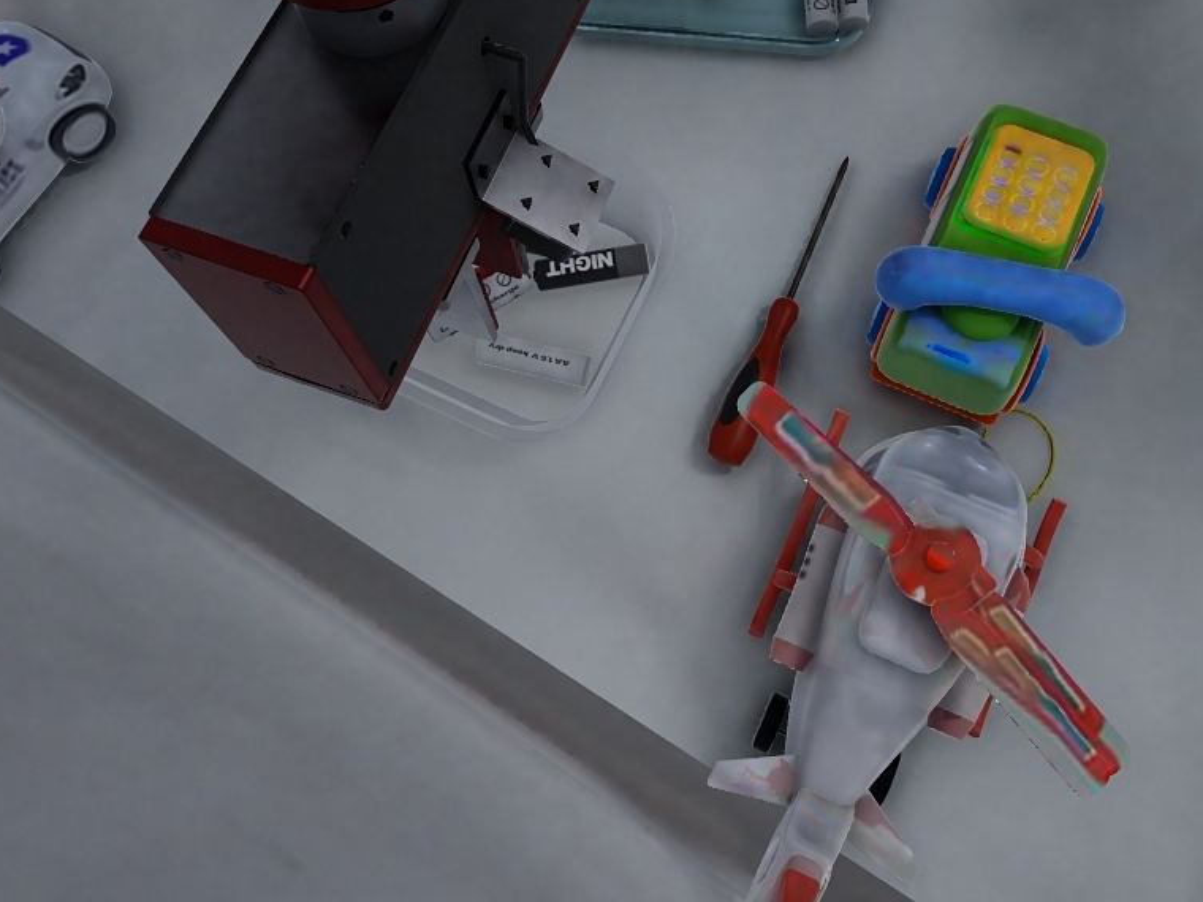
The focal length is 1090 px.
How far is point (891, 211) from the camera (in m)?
0.478
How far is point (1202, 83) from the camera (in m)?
0.484
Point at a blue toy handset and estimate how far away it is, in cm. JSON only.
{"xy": [947, 280], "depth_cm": 38.1}
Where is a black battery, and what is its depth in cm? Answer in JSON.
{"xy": [583, 266], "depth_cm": 46.4}
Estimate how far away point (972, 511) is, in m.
0.360
